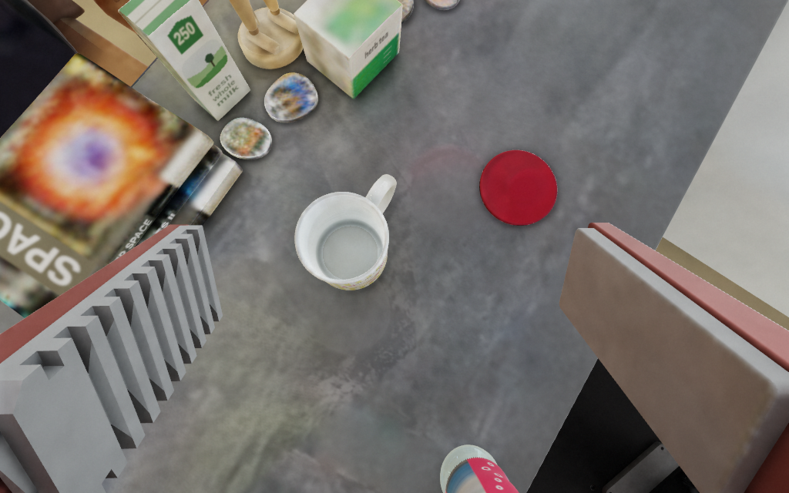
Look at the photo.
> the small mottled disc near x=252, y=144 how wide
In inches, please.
2.3
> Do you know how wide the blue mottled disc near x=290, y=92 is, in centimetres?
6.2
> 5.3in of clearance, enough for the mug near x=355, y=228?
yes
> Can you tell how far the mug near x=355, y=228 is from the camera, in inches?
15.9
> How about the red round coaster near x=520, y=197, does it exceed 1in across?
yes
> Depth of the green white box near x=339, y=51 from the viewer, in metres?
0.367
